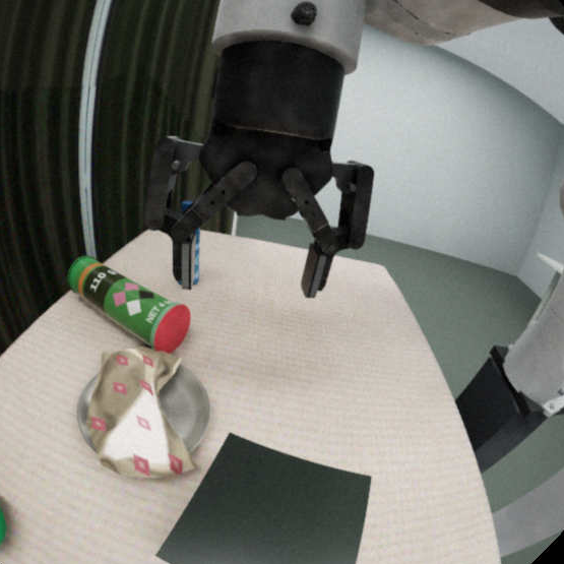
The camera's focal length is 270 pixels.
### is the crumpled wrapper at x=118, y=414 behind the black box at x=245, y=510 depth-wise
Yes.

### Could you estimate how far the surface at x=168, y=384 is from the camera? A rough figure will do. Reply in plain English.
Depth: 28 cm.

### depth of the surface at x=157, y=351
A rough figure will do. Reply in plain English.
Roughly 29 cm from the viewpoint.

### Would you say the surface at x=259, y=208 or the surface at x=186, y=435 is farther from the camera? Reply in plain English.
Probably the surface at x=186, y=435.

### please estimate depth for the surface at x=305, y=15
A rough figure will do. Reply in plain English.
The depth is 8 cm.

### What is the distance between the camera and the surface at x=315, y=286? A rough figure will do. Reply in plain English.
Maybe 20 cm.

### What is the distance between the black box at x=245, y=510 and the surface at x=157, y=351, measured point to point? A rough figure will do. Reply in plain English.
It's about 22 cm.

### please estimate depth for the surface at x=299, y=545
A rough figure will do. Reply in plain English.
Maybe 11 cm.

